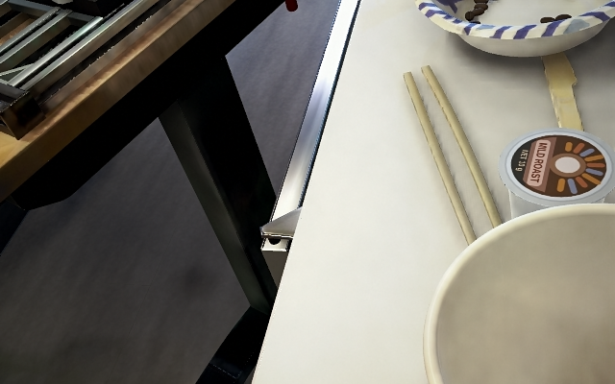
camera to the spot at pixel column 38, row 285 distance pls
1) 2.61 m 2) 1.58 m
2
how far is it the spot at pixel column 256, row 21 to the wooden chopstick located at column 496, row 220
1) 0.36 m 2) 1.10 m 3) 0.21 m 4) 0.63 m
4
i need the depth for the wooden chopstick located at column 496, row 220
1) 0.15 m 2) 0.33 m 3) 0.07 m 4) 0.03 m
2
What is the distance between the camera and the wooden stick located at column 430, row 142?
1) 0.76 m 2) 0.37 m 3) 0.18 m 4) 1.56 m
2
